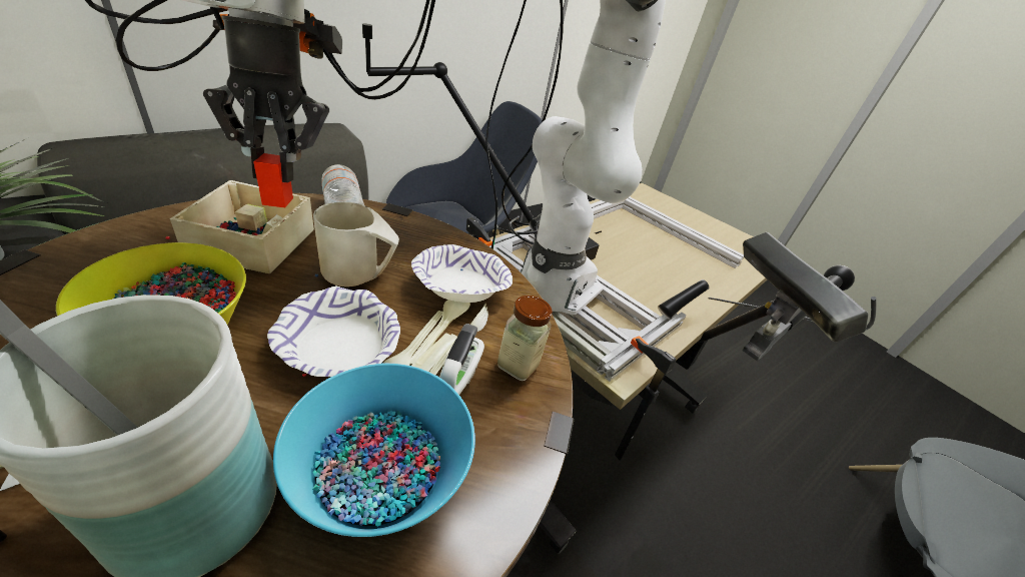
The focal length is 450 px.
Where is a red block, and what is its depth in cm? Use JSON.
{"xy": [264, 165], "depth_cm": 55.7}
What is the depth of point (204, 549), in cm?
34.7
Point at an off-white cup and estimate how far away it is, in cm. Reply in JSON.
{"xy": [335, 230], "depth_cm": 59.8}
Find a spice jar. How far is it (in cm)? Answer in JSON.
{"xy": [518, 336], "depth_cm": 54.1}
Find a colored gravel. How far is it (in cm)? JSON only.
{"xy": [352, 480], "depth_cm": 42.9}
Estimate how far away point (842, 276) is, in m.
0.733
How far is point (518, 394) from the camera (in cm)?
56.5
